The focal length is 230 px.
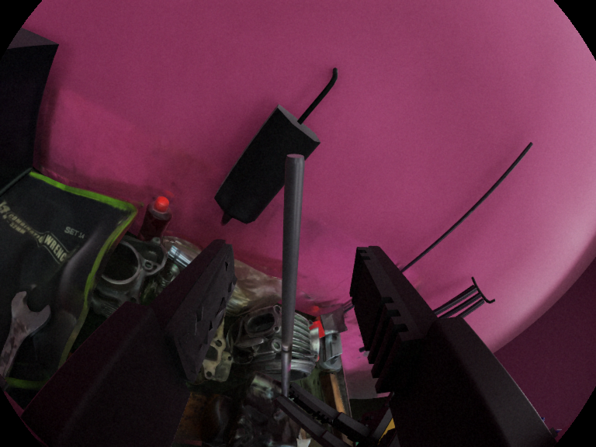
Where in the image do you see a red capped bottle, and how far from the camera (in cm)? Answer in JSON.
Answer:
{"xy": [156, 226], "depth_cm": 28.5}

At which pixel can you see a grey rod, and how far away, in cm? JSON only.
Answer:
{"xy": [292, 237], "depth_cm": 6.3}

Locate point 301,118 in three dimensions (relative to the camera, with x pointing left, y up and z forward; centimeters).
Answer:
(-0.4, 11.3, 23.4)

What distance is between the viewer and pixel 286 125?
0.216m

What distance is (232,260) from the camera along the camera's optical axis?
0.210 feet

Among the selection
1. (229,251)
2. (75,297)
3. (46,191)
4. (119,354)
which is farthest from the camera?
(46,191)

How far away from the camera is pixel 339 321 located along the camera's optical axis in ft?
1.506

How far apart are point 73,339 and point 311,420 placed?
0.803 ft

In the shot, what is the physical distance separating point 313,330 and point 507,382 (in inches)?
13.47

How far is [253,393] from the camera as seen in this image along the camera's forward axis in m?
0.209

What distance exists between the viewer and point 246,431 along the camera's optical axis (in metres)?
0.166

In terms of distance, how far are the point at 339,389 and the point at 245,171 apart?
42.9 centimetres

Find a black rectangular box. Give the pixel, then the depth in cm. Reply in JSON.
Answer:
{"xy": [246, 181], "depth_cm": 24.7}

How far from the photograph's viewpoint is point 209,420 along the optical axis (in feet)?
0.636

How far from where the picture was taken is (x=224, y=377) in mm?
246

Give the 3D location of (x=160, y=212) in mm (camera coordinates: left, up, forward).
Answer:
(183, 15, 274)

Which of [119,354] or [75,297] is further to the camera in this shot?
[75,297]

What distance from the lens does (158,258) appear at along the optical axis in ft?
0.991

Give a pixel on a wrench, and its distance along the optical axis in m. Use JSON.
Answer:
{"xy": [48, 311], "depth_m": 0.151}

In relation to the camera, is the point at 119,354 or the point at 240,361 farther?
the point at 240,361

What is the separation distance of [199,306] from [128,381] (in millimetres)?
22
